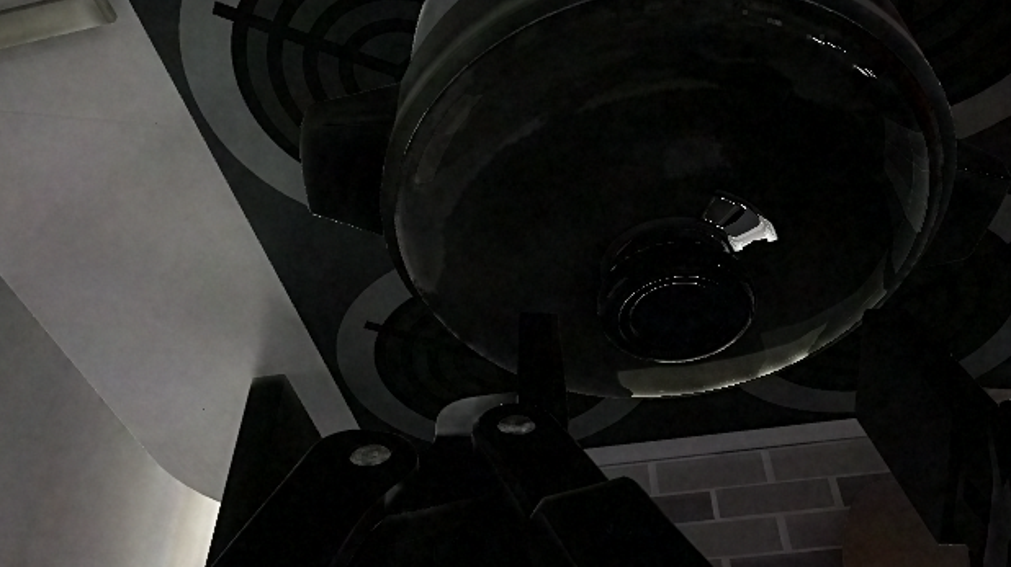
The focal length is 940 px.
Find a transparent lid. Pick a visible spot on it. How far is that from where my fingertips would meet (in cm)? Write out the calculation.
Where the fingertips would meet: pixel (701, 351), depth ~ 16.8 cm
Transparent lid: pixel (709, 160), depth ~ 17.9 cm
Forward = object depth - fingertip depth = 17.9 - 16.8 = 1.1 cm
Right of the fingertips ~ 0.4 cm
Down from the fingertips ~ -3.5 cm
Straight-line distance = sqrt(forward**2 + right**2 + down**2) = sqrt(1.1**2 + 0.4**2 + (-3.5)**2) = 3.7 cm
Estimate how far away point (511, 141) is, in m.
0.178
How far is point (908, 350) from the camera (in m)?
0.144
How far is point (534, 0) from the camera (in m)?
0.172
